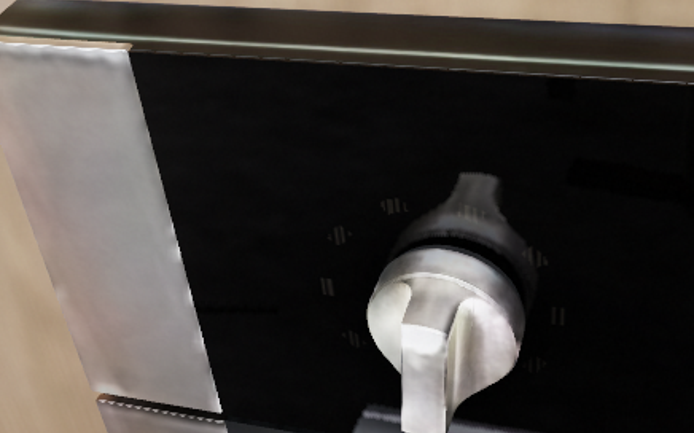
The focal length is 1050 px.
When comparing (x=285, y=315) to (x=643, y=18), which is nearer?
(x=643, y=18)

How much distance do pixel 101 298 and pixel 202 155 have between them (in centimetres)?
6.6

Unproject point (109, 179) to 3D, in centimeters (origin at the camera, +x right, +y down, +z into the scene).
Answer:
(-5.9, -0.9, 26.3)

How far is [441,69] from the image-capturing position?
21.6 centimetres

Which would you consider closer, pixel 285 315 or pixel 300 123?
pixel 300 123

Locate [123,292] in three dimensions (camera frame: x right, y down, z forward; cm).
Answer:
(-6.1, 2.1, 28.7)

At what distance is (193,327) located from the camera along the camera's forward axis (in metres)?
0.287

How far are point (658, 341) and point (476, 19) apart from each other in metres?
0.084

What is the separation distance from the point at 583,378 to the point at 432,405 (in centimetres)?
4.4

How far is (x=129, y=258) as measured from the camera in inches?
10.95

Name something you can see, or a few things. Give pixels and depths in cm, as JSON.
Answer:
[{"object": "oven knob", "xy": [473, 311], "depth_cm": 23.1}]

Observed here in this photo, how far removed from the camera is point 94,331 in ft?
0.989

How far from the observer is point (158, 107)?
24.4 centimetres

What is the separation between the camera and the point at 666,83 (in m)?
0.202

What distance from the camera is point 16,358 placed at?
36.9 cm

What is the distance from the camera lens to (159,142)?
25.1 cm

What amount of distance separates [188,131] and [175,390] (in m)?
0.094
